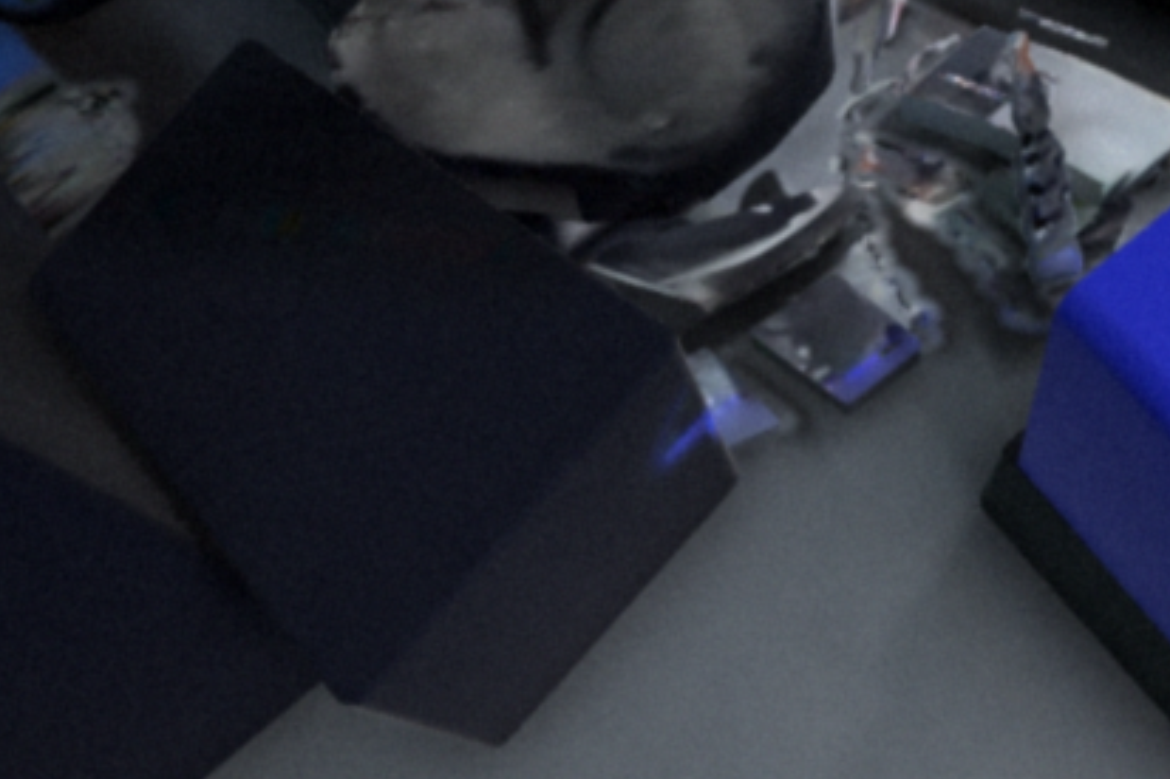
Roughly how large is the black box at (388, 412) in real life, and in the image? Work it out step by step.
True size: about 10.3 cm
Edges: (121, 175), (619, 617)
Size in pixels = sqrt((619 - 121)^2 + (617 - 175)^2) = 666 px
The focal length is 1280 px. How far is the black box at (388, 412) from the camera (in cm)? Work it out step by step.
Distance from the camera = focal length * true size / size in pixels = 1280 * 10.3 / 666 = 19.8 cm
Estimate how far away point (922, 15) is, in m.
0.259
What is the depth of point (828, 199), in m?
0.246
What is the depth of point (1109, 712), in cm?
22.0
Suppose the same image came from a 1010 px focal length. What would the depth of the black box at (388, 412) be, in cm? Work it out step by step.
Distance from the camera = focal length * true size / size in pixels = 1010 * 10.3 / 666 = 15.6 cm
